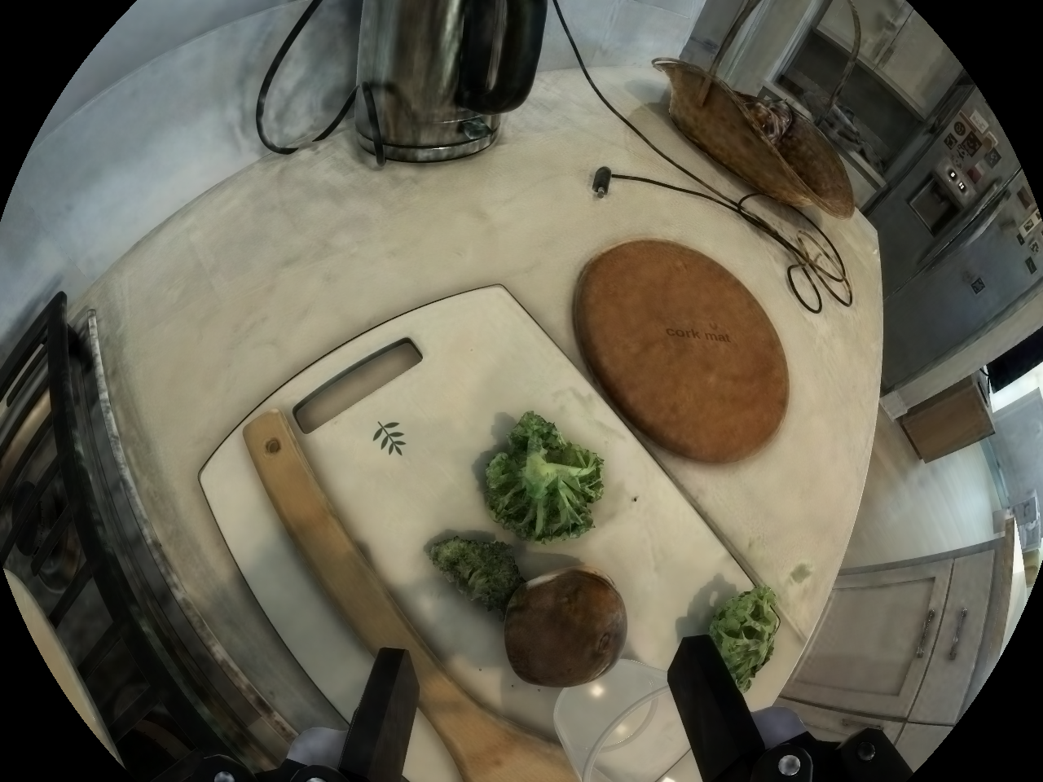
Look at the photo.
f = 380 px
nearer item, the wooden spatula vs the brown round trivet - the wooden spatula
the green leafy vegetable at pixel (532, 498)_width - 52 millimeters
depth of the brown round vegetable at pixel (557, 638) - 112 millimeters
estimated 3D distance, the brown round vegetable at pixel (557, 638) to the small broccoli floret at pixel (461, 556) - 55 millimeters
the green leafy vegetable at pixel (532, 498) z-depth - 154 millimeters
